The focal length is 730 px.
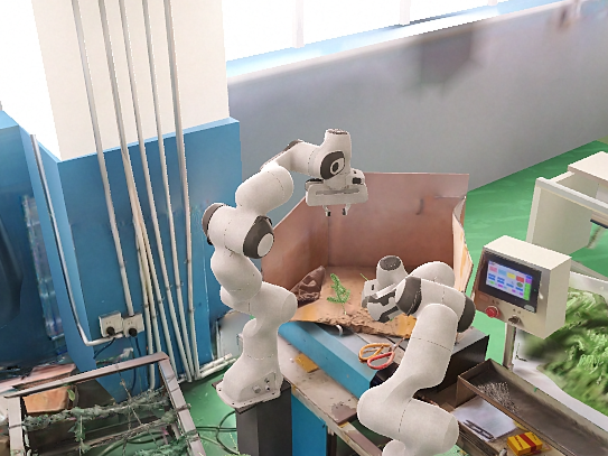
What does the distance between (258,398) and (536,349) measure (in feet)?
3.631

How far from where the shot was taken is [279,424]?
2.462 m

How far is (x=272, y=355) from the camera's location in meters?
2.328

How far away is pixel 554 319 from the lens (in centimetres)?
233.6

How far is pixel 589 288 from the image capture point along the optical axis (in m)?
3.018

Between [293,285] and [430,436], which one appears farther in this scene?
[293,285]

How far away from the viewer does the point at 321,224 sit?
2.763 m

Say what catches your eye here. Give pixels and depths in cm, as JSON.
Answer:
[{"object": "off-white control panel", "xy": [520, 271], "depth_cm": 230.2}, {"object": "long metal tray", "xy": [572, 434], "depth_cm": 217.5}]

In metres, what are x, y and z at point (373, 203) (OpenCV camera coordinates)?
(0.263, -0.093, 2.766)

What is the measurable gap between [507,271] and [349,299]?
24.22 inches

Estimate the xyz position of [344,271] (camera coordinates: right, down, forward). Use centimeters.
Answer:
(15.9, 17.2, 287.0)

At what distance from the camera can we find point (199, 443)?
2590 mm

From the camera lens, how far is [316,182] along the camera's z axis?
2.352 metres

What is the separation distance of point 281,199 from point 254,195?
0.327 ft

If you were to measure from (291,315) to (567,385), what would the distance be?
1.126 meters

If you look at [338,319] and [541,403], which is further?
[338,319]

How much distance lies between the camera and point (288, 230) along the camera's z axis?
8.366 feet

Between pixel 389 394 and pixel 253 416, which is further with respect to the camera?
pixel 253 416
